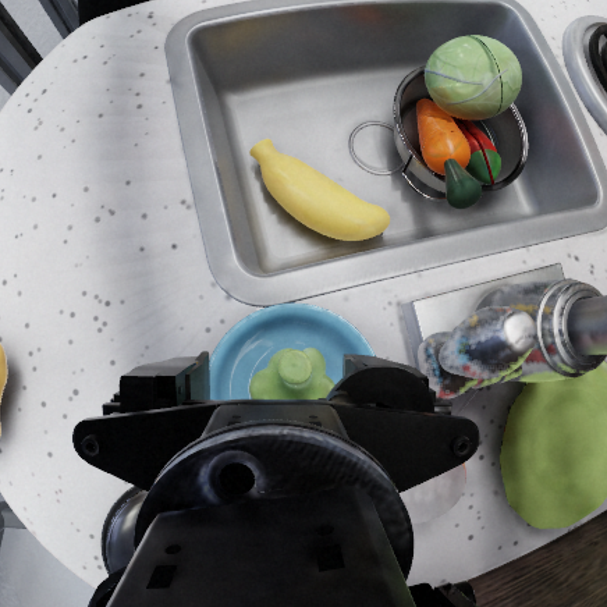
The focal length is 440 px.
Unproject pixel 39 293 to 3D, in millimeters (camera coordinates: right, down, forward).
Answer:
(-138, -7, 201)

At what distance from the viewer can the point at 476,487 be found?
20.7 cm

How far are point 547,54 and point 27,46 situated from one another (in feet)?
1.559

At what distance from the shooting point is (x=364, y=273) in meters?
0.212

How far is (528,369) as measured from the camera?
6.27 inches

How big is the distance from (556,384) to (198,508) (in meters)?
0.221

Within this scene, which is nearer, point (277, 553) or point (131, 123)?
point (277, 553)

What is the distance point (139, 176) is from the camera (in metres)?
0.212

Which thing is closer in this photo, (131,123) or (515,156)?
(131,123)

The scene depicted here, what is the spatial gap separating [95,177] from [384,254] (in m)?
0.157

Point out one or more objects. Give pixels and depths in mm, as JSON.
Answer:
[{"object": "green oval disc", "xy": [574, 471], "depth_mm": 210}, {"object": "faucet handle", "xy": [500, 333], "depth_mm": 111}, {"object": "green cabbage", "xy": [465, 68], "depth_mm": 226}, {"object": "yellow banana", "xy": [295, 184], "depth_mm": 252}]

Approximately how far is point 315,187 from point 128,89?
124mm

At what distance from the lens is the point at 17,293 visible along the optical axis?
20.0cm

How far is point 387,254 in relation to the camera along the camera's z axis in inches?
8.42

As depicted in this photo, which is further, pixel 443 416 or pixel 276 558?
pixel 443 416

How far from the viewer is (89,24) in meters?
0.221

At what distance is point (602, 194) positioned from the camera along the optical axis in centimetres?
23.1

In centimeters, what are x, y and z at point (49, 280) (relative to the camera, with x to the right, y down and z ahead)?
(-13.3, -1.3, 20.2)
